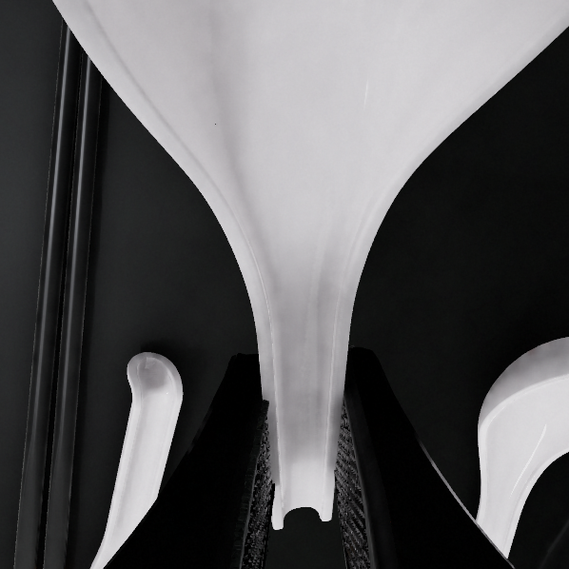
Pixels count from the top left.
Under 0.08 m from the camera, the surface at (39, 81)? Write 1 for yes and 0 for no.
0
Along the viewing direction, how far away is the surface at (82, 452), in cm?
about 18.4 cm
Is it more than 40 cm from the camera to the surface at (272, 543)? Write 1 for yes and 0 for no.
0
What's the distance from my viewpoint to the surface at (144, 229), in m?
about 0.145 m
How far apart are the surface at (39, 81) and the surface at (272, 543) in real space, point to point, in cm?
about 16.3 cm
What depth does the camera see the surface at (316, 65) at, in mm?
about 65 mm
